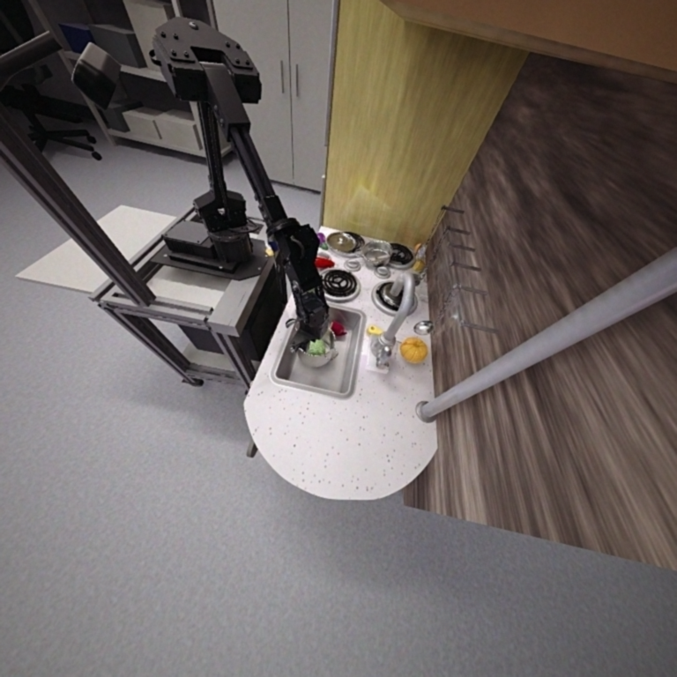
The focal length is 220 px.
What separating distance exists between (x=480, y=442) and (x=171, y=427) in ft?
3.345

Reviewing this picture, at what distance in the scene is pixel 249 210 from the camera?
1.724 m

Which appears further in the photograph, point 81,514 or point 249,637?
point 81,514

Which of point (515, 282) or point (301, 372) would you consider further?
point (301, 372)

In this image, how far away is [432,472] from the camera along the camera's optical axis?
1.362 ft

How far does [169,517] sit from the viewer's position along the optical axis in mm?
704

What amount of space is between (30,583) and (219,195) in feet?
3.749

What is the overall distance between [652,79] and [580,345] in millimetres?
260

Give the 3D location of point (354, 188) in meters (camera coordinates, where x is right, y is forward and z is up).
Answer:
(0.050, 0.660, 0.456)

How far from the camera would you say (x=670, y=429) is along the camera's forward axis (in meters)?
0.149

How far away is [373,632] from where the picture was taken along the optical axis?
0.630m

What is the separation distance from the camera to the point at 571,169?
27.0cm

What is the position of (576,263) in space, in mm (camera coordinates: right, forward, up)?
(260, 237, 82)

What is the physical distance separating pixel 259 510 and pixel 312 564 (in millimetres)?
233

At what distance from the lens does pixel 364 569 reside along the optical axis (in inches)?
27.52

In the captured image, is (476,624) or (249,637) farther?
(476,624)

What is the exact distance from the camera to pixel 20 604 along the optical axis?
1.884 feet
